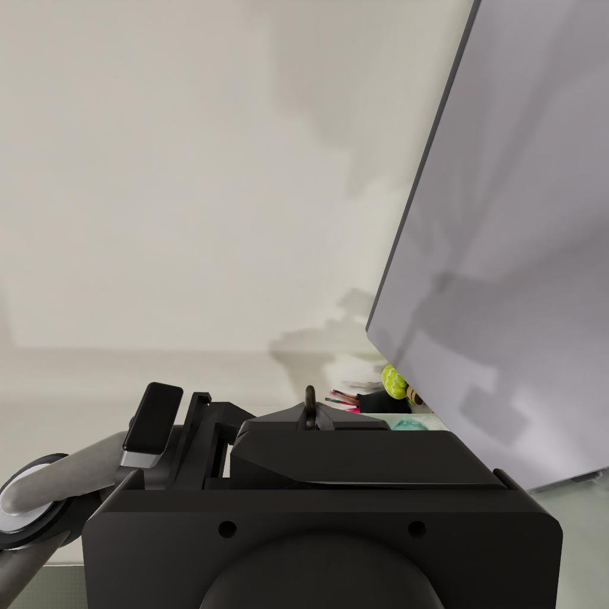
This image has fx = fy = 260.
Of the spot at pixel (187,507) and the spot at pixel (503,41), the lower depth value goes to the spot at pixel (187,507).
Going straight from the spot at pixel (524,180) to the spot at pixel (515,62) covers 6.7 cm.
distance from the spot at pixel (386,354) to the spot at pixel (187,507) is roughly 33.9 cm
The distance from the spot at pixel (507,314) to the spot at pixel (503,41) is 17.7 cm.
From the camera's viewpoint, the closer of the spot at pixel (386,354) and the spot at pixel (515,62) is the spot at pixel (515,62).
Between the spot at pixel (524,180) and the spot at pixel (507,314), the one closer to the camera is the spot at pixel (524,180).
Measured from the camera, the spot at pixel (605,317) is 15.5 cm away.
